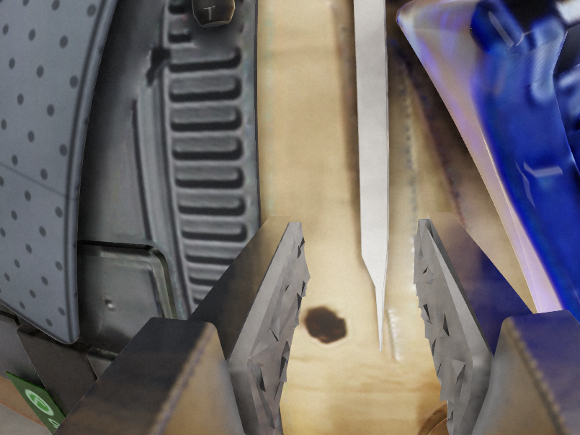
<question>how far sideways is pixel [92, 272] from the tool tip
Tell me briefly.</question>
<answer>3.0 inches left, more or less.</answer>
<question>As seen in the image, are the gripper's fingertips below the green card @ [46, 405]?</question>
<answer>No.</answer>
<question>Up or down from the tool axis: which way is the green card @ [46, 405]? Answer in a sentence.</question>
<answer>Shift down.</answer>
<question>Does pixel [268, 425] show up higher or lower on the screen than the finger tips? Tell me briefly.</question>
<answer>In the 2D image, pixel [268, 425] appears lower than the finger tips.</answer>
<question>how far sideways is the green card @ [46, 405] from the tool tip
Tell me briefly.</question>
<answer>5.4 inches left, more or less.</answer>
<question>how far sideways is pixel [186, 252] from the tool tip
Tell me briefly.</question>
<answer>1.7 inches left, more or less.</answer>
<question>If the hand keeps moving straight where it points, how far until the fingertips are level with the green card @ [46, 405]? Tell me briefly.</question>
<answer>Estimated 0.2 inches.</answer>
